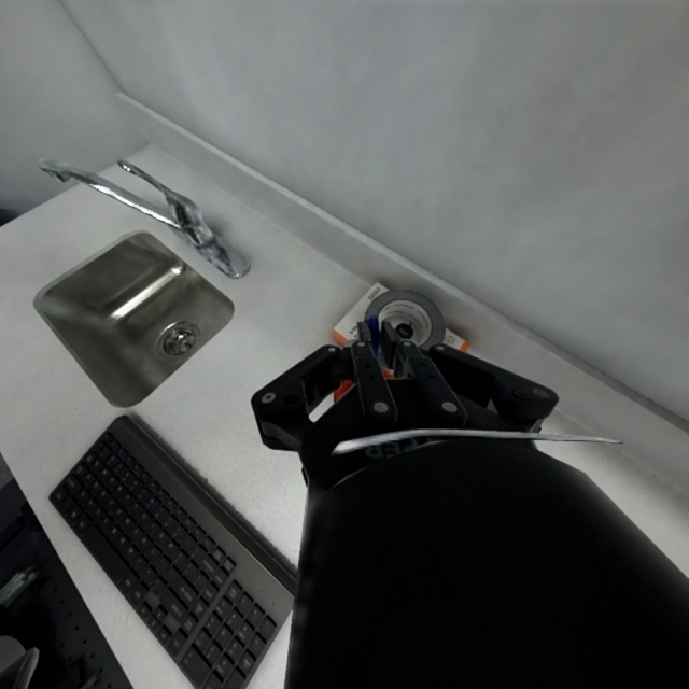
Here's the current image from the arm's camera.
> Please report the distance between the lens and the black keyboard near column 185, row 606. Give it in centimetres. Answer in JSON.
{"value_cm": 24.8}
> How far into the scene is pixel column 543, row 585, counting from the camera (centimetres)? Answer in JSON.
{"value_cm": 2.3}
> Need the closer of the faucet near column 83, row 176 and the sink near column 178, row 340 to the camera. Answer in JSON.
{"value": "faucet"}
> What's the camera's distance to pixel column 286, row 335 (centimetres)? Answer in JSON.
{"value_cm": 38.6}
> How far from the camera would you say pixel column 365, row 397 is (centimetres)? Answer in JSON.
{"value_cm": 7.8}
